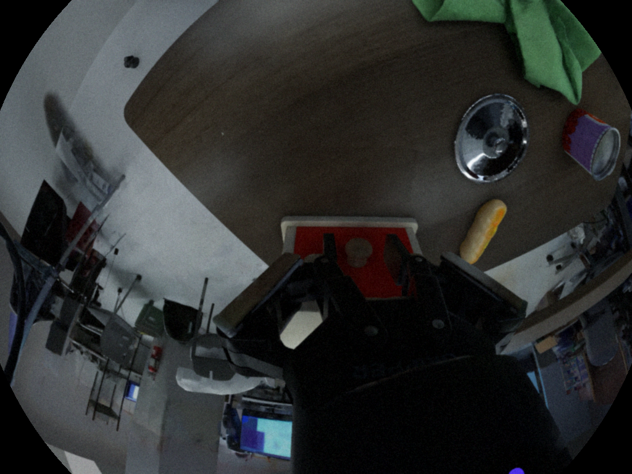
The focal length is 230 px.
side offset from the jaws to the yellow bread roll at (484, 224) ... 15.8 cm right.
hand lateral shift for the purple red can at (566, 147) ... 25.4 cm right.
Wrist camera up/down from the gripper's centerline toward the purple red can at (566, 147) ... Up.
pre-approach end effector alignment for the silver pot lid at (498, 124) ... 13.7 cm right / 10.6 cm up.
